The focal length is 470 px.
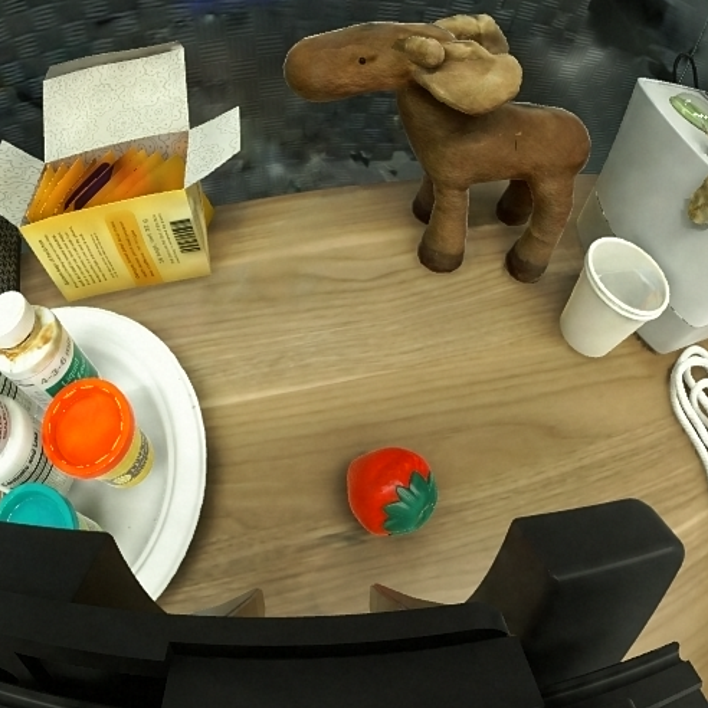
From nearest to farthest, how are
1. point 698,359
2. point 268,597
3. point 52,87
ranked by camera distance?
1. point 268,597
2. point 52,87
3. point 698,359

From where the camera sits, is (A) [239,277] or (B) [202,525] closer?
(B) [202,525]

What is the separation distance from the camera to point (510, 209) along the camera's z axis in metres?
0.341

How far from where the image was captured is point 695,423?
0.270 meters

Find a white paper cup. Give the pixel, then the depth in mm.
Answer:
(606, 315), 258 mm

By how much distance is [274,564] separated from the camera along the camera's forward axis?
0.736 ft

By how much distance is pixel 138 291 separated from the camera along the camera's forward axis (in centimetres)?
30.3

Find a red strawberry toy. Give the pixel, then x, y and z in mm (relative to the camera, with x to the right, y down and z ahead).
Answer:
(380, 501), at (13, 67, 206)

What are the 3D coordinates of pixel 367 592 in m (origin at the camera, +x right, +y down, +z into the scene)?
(0.008, 0.123, 0.221)

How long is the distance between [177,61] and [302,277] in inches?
7.16

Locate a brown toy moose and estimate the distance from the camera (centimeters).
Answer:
(432, 61), 19.3 centimeters

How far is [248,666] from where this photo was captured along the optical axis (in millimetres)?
31

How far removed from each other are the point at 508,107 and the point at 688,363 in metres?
0.221

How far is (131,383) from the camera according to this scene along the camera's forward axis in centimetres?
26.6

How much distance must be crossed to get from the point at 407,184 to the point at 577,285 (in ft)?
0.549

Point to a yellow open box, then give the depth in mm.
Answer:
(144, 242), 266 mm

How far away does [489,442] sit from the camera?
0.874 feet

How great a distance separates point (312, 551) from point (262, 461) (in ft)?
0.189

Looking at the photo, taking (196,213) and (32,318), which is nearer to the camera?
(32,318)

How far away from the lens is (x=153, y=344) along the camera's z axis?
0.851ft

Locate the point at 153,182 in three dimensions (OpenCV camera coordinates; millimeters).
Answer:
(-131, -115, 276)
